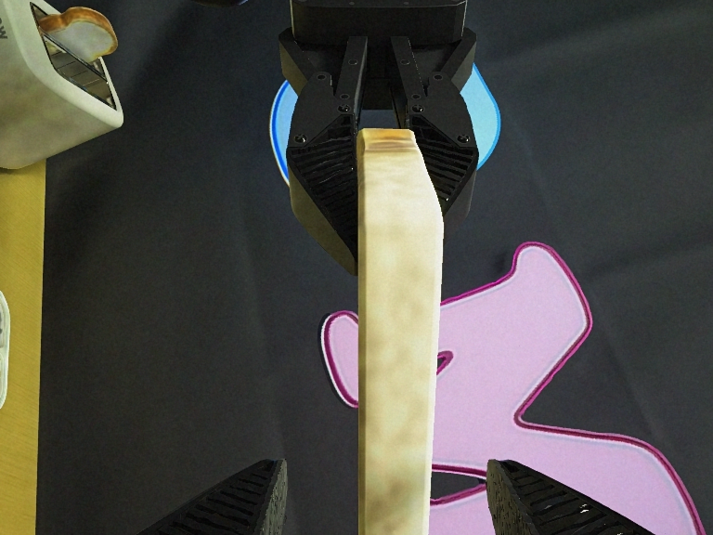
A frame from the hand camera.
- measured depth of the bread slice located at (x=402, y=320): 142 mm.
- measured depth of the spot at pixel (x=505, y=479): 134 mm.
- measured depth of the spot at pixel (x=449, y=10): 279 mm.
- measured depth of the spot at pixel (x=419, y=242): 136 mm.
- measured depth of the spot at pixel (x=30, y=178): 895 mm.
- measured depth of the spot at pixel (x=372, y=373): 147 mm.
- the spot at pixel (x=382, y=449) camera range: 155 mm.
